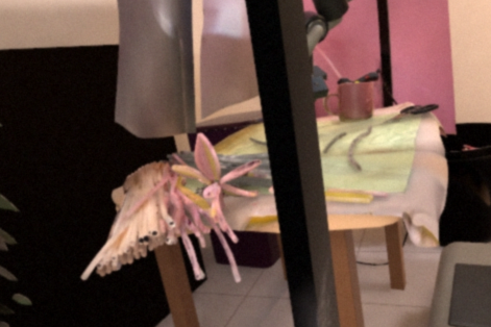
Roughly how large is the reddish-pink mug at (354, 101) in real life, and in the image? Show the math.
True span ≈ 12.1 cm
Opposite edges: (323, 103), (373, 101)
Apparent span = √((373 - 323)² + (103 - 101)²) = 50 px
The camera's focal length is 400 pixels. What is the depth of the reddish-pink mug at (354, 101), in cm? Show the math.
Depth = focal length · true span / apparent span = 400 · 12.1 / 50 = 96.8 cm
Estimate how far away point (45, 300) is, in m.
0.862
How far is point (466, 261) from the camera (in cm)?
81.4
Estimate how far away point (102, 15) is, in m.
1.332
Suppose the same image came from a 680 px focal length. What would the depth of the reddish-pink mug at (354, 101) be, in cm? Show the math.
Depth = focal length · true span / apparent span = 680 · 12.1 / 50 = 164.6 cm
